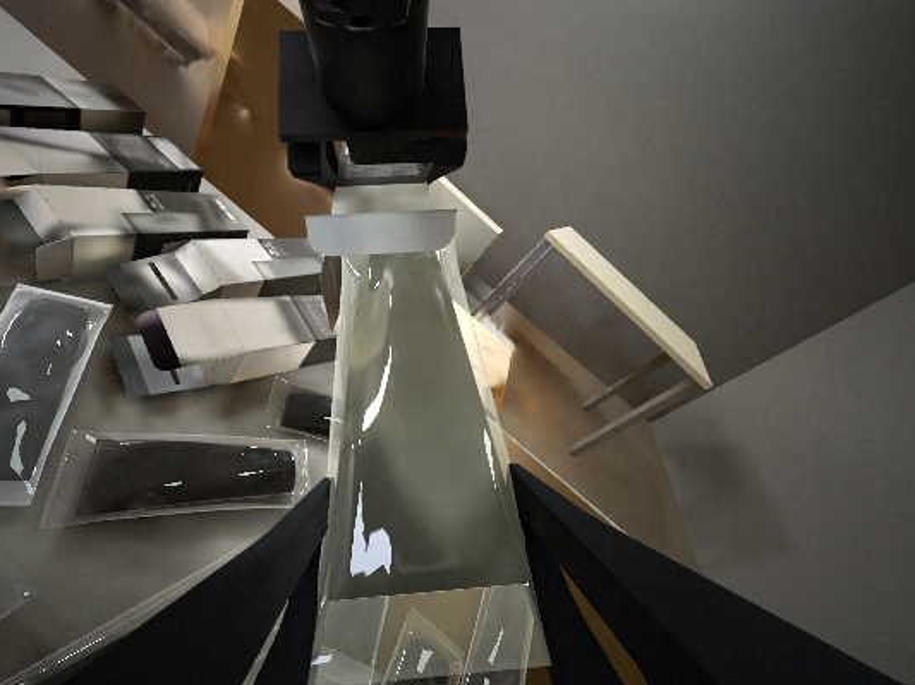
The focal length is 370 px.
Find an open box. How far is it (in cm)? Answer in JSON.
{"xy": [277, 330], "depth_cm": 35.9}
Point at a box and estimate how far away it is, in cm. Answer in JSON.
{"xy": [45, 105], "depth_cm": 35.5}
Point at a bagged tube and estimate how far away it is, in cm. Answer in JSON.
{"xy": [466, 577], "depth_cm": 8.7}
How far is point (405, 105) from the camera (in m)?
0.195
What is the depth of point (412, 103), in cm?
19.9
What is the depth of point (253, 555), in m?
0.068
